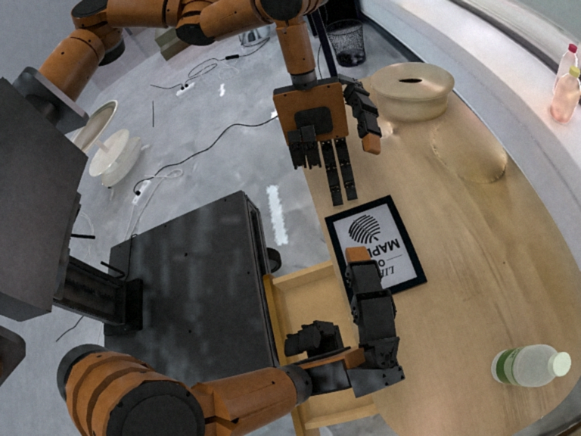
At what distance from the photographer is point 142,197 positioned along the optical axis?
1.662 meters

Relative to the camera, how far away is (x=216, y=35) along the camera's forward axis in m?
0.468

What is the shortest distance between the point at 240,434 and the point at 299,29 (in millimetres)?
497

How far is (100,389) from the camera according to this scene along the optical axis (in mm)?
125

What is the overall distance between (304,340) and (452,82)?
677mm

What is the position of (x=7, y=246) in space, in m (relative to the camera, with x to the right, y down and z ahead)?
(-0.408, 0.041, 0.258)

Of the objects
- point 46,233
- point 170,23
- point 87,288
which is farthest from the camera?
point 87,288

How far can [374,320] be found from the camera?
25.8 centimetres

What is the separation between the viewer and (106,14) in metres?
0.425

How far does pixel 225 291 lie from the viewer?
27.09 inches

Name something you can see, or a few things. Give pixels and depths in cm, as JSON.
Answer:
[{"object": "peach bottle", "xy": [570, 92], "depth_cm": 46.4}, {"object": "round tiered stand", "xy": [109, 160], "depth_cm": 171.1}, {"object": "clear water bottle", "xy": [535, 373], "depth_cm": 21.8}, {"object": "black mesh waste bin", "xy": [359, 59], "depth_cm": 157.7}]

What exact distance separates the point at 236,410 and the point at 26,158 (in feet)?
1.636

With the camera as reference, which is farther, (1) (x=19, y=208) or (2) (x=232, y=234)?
(2) (x=232, y=234)

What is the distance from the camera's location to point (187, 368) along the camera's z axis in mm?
615

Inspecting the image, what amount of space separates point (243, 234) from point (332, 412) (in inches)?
19.86

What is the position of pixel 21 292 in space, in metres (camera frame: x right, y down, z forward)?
(-0.383, 0.106, 0.260)

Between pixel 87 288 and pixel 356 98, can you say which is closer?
pixel 356 98

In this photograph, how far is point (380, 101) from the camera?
691 millimetres
